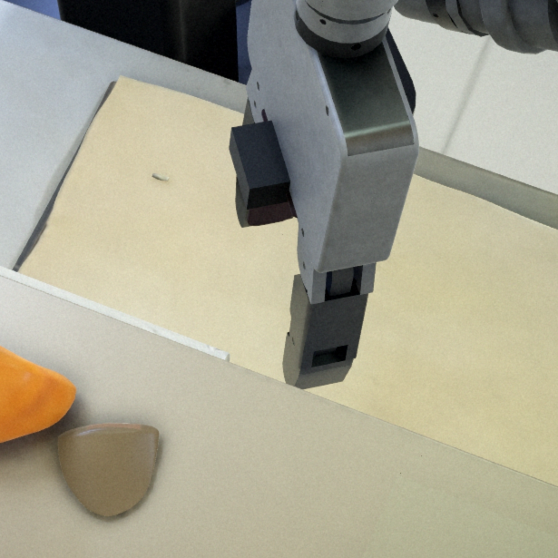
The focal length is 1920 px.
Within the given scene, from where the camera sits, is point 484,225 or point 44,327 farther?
point 484,225

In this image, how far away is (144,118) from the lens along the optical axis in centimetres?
143.1

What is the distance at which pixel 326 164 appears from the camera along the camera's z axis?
0.950 metres

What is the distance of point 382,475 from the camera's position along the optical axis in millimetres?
805

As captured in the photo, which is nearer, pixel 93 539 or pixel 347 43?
pixel 93 539

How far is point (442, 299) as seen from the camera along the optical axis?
136.1 centimetres

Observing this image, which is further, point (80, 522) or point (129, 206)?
point (129, 206)

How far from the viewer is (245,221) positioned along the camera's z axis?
1.209 metres

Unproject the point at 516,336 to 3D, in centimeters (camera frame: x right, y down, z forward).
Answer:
(16.7, 4.0, 134.8)

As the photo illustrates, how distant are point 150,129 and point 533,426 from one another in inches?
14.21

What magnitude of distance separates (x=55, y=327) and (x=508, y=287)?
0.589 meters

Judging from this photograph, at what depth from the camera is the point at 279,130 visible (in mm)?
1042

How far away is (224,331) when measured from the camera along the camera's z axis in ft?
4.428

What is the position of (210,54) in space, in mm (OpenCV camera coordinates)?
(-73, -236, 2022)

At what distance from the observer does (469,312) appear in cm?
135.6

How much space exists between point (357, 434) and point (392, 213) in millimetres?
190

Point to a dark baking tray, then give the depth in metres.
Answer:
[31, 240], 1.387 metres

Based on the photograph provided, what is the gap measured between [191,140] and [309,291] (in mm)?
394
